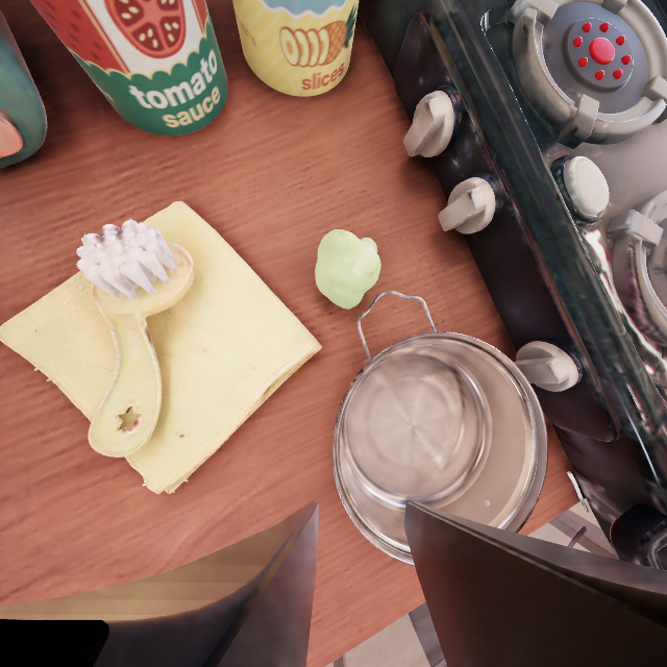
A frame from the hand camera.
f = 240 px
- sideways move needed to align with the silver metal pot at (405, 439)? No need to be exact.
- Right by 3 cm.
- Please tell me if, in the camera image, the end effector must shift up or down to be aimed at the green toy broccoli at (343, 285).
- Up.
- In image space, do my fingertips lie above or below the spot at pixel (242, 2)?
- Below.
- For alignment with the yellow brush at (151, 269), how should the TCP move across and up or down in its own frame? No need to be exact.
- Left by 8 cm and up by 8 cm.
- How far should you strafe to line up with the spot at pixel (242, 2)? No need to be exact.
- Left by 5 cm.
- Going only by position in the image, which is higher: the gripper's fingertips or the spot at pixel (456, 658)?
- The gripper's fingertips.
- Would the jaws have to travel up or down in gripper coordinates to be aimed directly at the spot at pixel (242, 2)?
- Up.
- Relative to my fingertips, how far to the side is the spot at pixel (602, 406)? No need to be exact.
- Right by 11 cm.
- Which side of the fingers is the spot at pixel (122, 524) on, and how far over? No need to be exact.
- Left by 11 cm.
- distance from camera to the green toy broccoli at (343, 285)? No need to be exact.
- 11 cm.
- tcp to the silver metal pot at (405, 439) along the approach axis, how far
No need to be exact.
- 5 cm.
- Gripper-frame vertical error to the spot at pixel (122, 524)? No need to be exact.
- Down by 4 cm.
